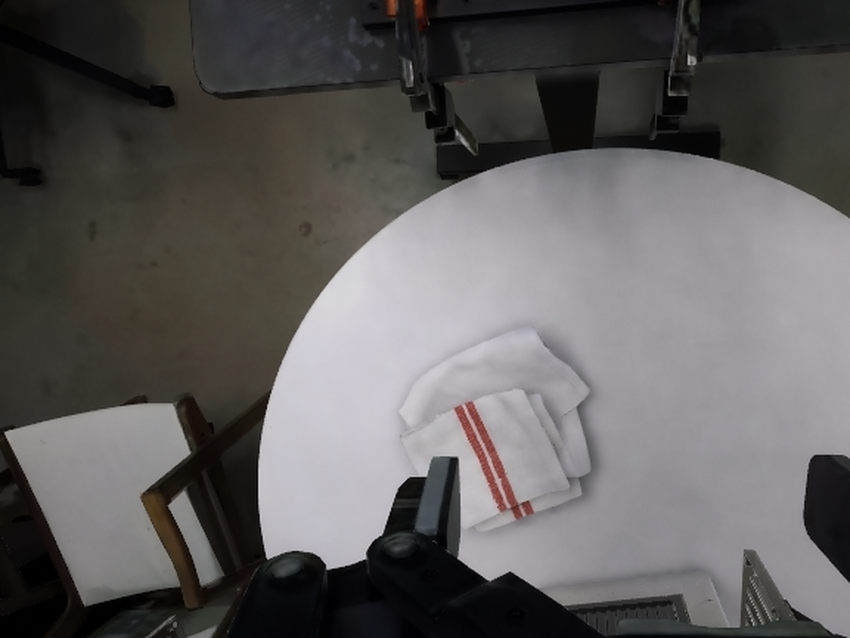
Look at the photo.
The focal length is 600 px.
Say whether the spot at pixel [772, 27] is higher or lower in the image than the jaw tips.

Higher

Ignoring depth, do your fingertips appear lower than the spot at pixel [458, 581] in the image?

No

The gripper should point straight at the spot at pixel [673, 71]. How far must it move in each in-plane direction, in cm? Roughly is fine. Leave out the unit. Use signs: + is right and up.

10, 16

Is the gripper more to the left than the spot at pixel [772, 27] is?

Yes

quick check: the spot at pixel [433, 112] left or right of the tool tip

left

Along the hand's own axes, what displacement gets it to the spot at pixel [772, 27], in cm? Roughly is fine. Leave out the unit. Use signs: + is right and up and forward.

18, 19, 35

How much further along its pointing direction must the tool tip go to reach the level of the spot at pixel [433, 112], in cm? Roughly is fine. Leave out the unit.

42

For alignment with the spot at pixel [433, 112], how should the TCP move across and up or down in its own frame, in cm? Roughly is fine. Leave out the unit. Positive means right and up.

-8, 14

